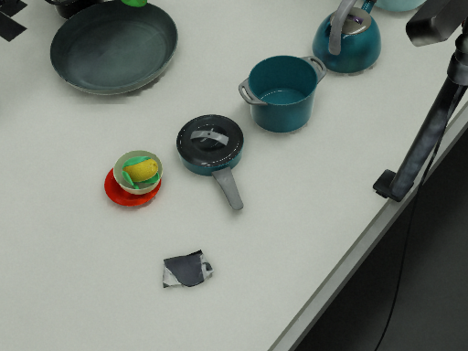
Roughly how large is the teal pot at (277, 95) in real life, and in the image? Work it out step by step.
Actual size: about 13.3 cm
Opposite edges: (264, 129), (291, 55)
Apparent size = sqrt((291 - 264)^2 + (129 - 55)^2) = 79 px
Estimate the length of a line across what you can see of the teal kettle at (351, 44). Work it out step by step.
Actual size: about 11.9 cm
Opposite edges: (325, 17), (371, 65)
Apparent size = sqrt((371 - 325)^2 + (65 - 17)^2) = 66 px
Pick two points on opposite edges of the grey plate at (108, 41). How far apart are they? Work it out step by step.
Actual size: about 24.7 cm
Opposite edges: (50, 47), (176, 47)
Apparent size = 176 - 50 = 126 px
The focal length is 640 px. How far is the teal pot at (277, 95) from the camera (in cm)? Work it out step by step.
Distance = focal length * actual size / apparent size = 640 * 13.3 / 79 = 107.7 cm
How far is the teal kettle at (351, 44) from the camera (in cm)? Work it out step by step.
Distance = focal length * actual size / apparent size = 640 * 11.9 / 66 = 115.4 cm
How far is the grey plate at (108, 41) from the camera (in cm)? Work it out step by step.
Distance = focal length * actual size / apparent size = 640 * 24.7 / 126 = 125.5 cm
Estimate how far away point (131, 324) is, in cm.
93.8
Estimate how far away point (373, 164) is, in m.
1.040
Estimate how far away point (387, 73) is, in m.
1.145
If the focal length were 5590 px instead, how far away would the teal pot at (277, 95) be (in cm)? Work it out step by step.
Distance = focal length * actual size / apparent size = 5590 * 13.3 / 79 = 941.1 cm
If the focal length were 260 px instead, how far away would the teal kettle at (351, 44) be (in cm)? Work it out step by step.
Distance = focal length * actual size / apparent size = 260 * 11.9 / 66 = 46.9 cm
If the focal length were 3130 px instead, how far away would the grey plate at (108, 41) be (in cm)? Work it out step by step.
Distance = focal length * actual size / apparent size = 3130 * 24.7 / 126 = 613.6 cm
